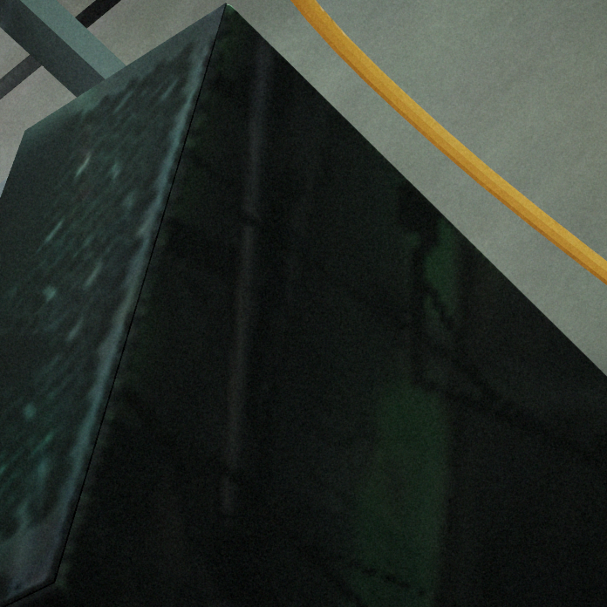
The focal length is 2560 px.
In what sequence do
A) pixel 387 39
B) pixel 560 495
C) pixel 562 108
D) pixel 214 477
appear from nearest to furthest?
1. pixel 214 477
2. pixel 560 495
3. pixel 562 108
4. pixel 387 39

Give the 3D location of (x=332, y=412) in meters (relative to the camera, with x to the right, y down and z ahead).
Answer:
(0.022, 0.080, 1.882)

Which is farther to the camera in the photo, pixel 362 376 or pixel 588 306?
pixel 588 306

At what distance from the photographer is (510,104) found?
2.812 metres

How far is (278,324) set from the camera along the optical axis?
187.4 cm

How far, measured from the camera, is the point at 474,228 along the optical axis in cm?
269.3

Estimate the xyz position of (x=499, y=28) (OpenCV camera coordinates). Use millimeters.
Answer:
(226, -317, 2949)

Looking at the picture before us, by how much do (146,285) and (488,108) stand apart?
1131mm

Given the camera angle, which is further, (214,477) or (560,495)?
(560,495)

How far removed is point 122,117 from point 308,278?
204mm

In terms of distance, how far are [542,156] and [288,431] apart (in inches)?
36.71

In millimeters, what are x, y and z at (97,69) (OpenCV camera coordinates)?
(-232, -264, 2883)

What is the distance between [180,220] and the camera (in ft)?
6.020

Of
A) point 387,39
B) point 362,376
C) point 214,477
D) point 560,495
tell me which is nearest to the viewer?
point 214,477

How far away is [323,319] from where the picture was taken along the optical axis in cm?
192.2

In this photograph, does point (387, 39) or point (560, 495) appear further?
point (387, 39)

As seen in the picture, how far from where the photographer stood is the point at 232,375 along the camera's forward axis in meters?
1.806

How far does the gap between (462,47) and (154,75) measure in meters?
1.030

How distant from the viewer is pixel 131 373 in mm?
1721

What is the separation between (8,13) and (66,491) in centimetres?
127.5

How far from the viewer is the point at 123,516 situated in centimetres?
165.5

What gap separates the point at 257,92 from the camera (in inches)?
77.93

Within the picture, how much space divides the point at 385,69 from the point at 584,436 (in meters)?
1.032
